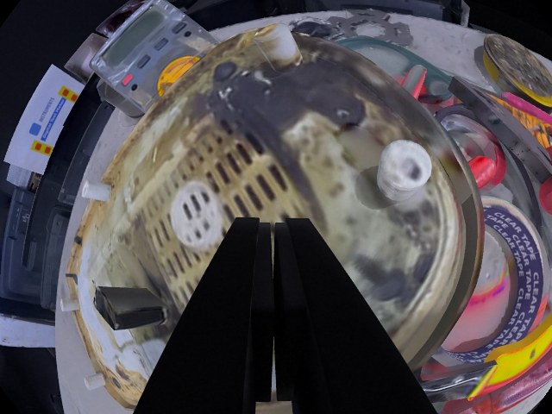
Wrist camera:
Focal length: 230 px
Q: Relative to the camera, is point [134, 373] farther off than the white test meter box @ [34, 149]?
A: No.
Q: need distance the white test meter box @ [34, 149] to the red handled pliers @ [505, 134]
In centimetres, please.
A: 140 centimetres.
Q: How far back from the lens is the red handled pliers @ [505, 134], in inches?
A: 3 inches.
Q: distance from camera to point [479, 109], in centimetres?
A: 9 centimetres.
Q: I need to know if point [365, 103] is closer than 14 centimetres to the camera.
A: Yes.
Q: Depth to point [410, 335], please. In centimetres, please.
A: 7 centimetres.
